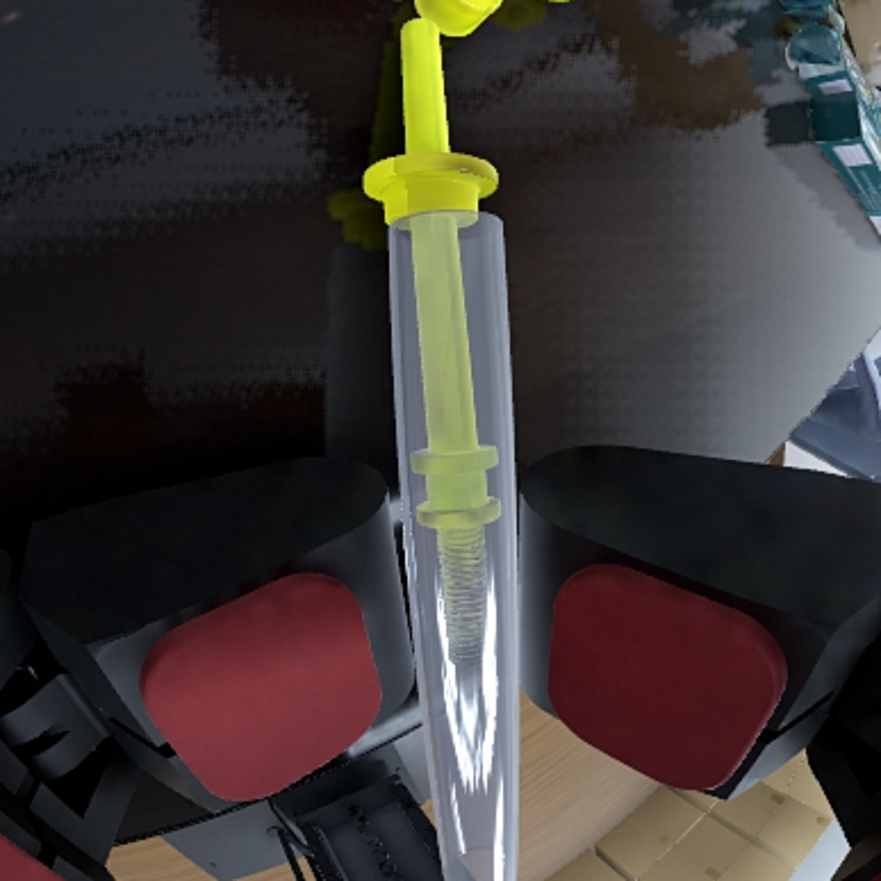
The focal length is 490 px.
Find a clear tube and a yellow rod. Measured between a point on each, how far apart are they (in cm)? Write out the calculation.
Clear tube: pixel (470, 693), depth ≈ 7.0 cm
Yellow rod: pixel (429, 133), depth ≈ 7.6 cm
Offset in the image plane ≈ 9.3 cm
Depth offset = 7.6 − 7.0 = 0.6 cm
Distance = √(offset in the image plane² + depth offset²) = √(9.3² + 0.6²) = 9.3 cm
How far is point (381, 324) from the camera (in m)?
0.090
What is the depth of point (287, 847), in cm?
34.6
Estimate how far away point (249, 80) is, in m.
0.070
